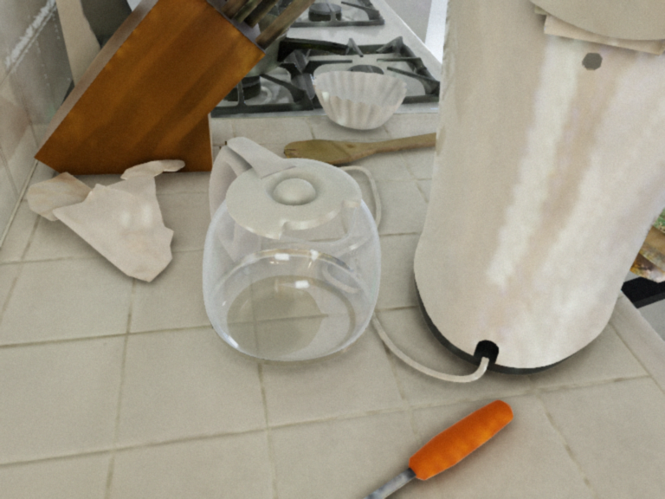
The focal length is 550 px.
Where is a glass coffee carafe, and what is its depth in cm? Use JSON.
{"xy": [288, 260], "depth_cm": 38.1}
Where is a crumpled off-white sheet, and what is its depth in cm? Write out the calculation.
Location: (139, 247)
Endpoints: (28, 202), (162, 220)
Size in pixels = √((162 − 28)² + (220 − 202)²) = 135 px
Physical size ≈ 14.6 cm
Distance from the camera = focal length × physical size / size in pixels = 550 × 14.6 / 135 = 59.5 cm
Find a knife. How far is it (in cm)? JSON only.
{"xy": [297, 9], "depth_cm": 59.8}
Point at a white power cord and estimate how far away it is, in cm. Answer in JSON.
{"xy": [406, 359], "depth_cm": 46.3}
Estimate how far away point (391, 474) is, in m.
0.39
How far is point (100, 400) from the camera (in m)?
0.42
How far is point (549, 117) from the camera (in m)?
0.32
